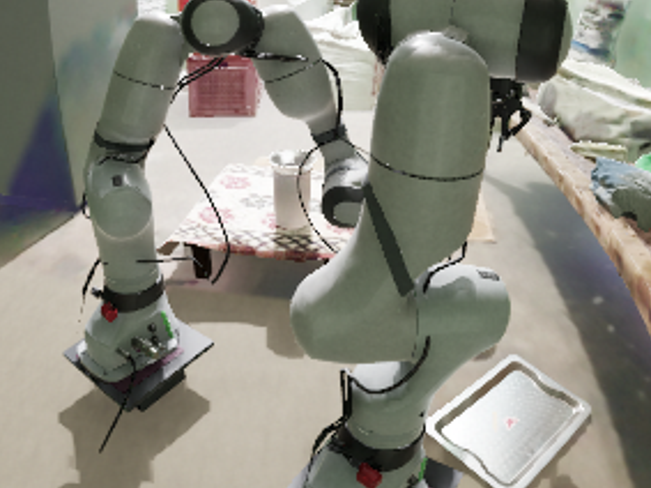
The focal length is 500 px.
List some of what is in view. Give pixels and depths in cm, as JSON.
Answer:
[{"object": "silver steel tray", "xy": [532, 406], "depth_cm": 98.2}]

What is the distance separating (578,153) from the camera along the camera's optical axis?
1.230 metres

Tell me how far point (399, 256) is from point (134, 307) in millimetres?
608

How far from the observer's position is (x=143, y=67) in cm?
69.4

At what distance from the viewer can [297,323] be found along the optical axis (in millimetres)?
520

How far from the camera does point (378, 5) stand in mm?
433

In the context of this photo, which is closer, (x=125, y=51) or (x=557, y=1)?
(x=557, y=1)

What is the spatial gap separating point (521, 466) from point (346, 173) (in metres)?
0.654

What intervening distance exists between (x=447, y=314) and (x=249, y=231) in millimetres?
830

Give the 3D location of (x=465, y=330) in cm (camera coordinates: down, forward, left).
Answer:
(9.2, 51.5, -15.0)

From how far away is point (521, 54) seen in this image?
40.1 centimetres

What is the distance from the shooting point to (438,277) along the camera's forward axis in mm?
531

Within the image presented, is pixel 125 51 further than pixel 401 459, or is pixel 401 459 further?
pixel 125 51

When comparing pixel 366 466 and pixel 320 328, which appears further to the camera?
pixel 366 466

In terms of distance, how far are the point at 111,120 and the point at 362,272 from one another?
497mm

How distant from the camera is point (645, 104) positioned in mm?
1467

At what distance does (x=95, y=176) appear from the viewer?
0.747m

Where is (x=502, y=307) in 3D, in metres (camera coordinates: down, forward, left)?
(0.070, 0.526, -0.195)
